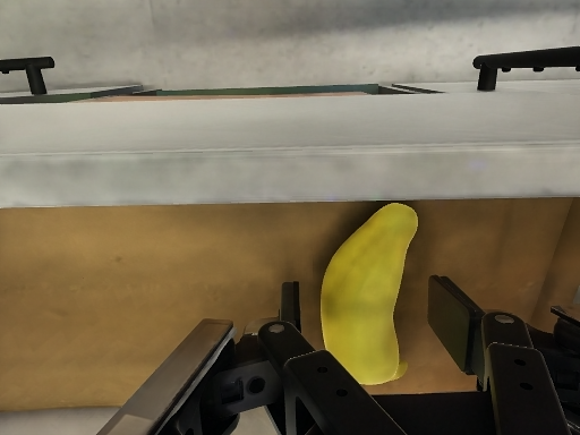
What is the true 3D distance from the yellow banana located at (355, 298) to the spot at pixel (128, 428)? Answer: 9.4 centimetres
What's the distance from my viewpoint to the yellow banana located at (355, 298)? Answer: 15.2 centimetres
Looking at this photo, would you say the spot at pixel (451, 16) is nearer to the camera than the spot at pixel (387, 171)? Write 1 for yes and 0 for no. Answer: 0
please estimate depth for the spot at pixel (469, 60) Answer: 59.3 centimetres
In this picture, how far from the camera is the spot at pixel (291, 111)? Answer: 15.2 centimetres
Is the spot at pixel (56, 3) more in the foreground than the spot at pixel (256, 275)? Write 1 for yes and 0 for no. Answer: 0
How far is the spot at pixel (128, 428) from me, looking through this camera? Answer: 7.6 centimetres
